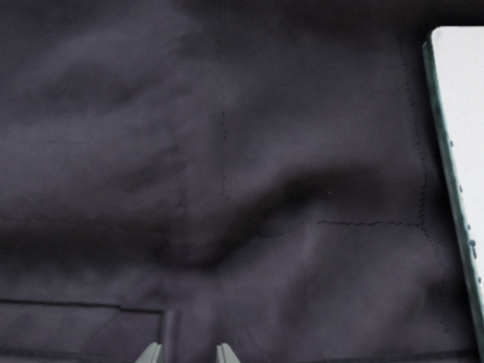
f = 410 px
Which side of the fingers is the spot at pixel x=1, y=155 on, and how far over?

left by 65 mm

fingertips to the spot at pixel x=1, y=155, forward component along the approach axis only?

approximately 55 mm

